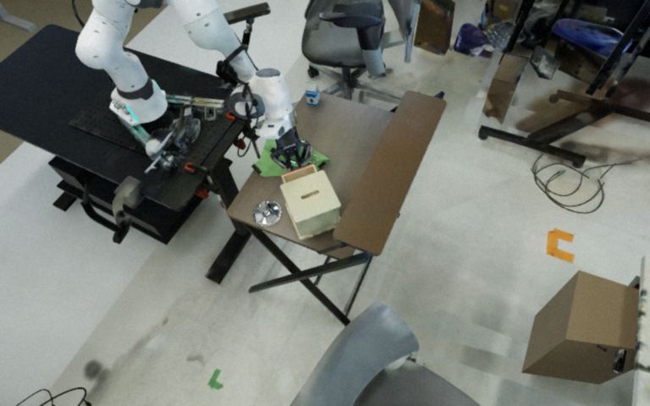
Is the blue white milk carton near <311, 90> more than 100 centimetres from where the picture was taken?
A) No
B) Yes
B
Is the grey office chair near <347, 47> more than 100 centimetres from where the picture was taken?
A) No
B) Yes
B
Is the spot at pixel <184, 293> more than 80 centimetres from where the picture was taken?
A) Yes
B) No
A
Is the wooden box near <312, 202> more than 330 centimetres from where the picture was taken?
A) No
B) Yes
A
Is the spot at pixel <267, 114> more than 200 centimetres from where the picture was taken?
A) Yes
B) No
B
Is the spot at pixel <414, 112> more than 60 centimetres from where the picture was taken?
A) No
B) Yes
B
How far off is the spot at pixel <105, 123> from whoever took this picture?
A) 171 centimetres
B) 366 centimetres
A
